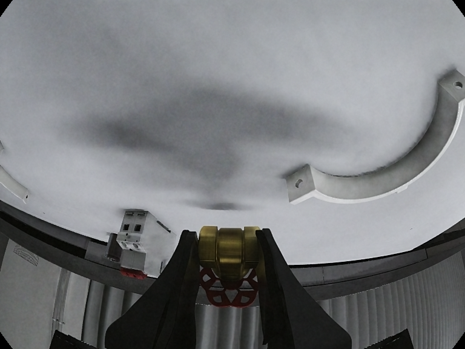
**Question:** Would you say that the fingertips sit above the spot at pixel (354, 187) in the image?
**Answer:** nope

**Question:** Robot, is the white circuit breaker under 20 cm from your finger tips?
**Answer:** yep

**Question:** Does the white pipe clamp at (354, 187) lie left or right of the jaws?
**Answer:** right

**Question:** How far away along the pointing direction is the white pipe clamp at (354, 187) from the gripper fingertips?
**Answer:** about 3.2 cm

